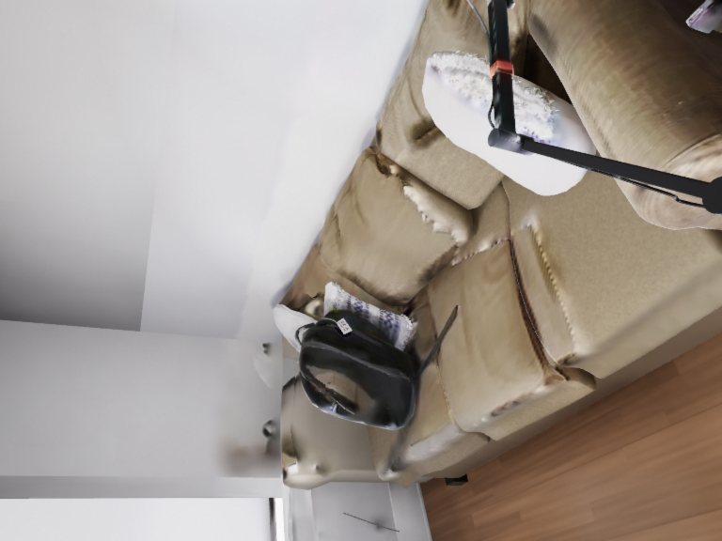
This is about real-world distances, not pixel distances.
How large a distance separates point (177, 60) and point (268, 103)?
0.312 m

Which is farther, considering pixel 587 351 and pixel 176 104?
pixel 176 104

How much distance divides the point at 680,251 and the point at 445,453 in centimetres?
107.3

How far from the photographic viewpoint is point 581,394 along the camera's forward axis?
140.5 cm

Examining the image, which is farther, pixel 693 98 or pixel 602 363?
pixel 602 363

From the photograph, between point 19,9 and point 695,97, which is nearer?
point 695,97

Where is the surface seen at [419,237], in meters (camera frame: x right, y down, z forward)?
(0.189, -0.108, 1.765)

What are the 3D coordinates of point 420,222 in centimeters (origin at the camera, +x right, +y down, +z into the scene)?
(18.8, -15.3, 172.3)

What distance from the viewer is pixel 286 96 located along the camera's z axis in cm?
175.8

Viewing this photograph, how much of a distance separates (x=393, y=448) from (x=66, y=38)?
5.806 feet

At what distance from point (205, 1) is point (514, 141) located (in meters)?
1.115

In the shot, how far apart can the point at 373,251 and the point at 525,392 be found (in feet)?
2.355

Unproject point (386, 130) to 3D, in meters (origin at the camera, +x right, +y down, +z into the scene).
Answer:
(0.078, -0.432, 1.669)

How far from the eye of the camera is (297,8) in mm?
1526

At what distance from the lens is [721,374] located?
4.853ft

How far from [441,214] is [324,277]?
0.653 meters

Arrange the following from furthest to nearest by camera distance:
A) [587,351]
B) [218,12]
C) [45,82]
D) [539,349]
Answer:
1. [45,82]
2. [218,12]
3. [539,349]
4. [587,351]

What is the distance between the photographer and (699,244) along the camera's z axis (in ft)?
3.409

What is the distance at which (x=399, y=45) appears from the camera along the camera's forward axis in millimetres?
1664

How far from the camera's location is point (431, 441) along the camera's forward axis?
1.821 m

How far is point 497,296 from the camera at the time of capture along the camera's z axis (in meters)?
1.575

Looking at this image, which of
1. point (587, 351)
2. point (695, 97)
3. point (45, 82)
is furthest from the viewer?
point (45, 82)

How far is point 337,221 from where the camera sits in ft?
6.383
